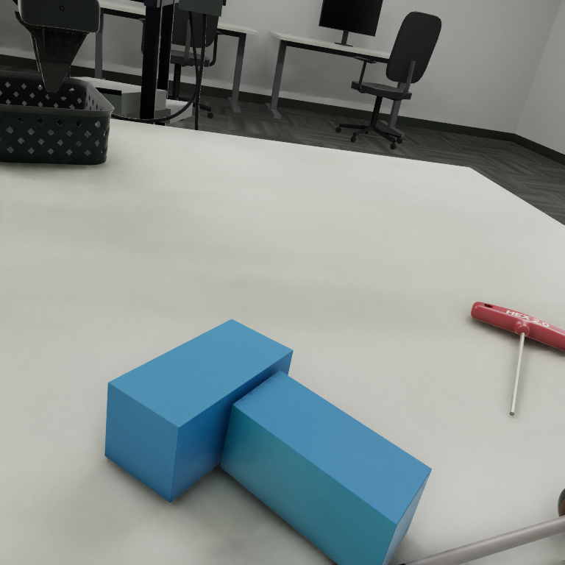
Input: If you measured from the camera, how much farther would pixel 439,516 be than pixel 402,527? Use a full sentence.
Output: Along the viewing axis, pixel 439,516 lies beyond pixel 402,527 by 38 millimetres.
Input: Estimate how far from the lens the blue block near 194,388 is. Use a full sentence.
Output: From the lens, the blue block near 194,388 is about 235 millimetres away.
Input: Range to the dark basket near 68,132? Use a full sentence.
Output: The depth of the dark basket near 68,132 is 708 millimetres.
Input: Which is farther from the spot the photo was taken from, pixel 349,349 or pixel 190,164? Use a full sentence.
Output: Depth comparison of pixel 349,349 and pixel 190,164: the farther is pixel 190,164.
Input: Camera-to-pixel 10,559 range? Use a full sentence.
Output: Relative to the camera, pixel 10,559 sits at a depth of 197 millimetres.
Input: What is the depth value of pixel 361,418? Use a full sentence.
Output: The range from the camera to pixel 361,418 is 301 millimetres.
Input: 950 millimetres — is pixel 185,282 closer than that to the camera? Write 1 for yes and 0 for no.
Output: 1
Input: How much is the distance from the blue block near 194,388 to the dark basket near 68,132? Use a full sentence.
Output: The segment joining the blue block near 194,388 and the dark basket near 68,132 has a length of 579 millimetres.
